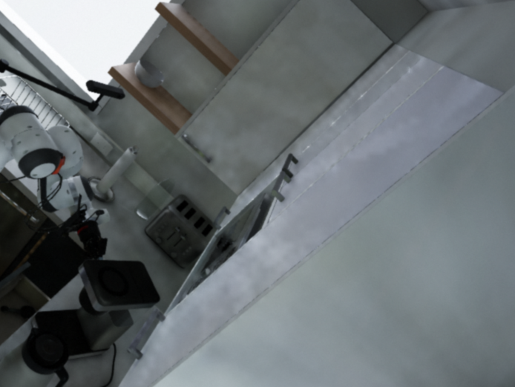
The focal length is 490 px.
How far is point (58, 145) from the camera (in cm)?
138.1
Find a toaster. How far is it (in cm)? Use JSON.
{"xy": [182, 232], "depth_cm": 239.9}
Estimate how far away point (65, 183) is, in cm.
168.3
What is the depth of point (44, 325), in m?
1.629
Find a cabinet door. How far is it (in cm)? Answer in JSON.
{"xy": [335, 48], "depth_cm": 197.9}
